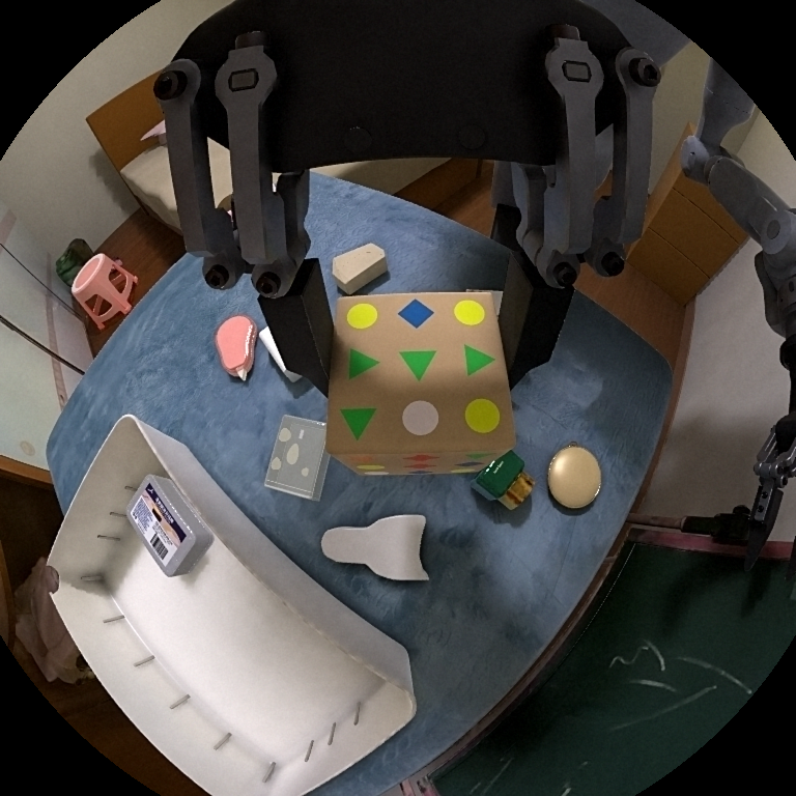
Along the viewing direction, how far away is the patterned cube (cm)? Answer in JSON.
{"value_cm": 9.3}
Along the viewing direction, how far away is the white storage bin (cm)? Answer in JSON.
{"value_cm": 19.5}
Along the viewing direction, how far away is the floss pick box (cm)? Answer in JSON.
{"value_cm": 21.7}
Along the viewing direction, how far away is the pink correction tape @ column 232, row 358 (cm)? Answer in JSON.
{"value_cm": 30.3}
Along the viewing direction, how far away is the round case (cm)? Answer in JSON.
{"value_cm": 24.3}
